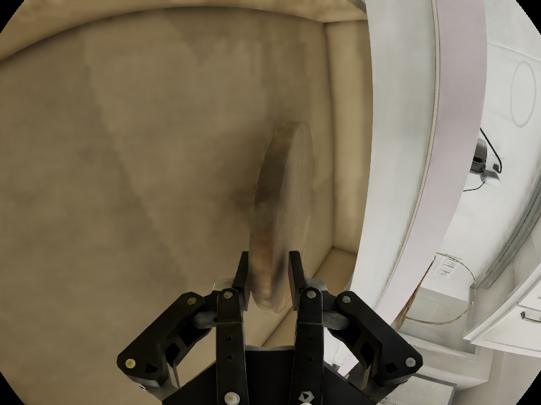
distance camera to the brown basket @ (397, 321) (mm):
517
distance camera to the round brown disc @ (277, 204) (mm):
120
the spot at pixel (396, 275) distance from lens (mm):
234
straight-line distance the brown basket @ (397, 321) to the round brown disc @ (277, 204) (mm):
654
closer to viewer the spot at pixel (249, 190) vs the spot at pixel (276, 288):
spot at pixel (276, 288)
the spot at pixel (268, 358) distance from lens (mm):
76
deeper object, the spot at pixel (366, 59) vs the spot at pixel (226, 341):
spot at pixel (366, 59)
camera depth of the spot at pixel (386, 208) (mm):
235
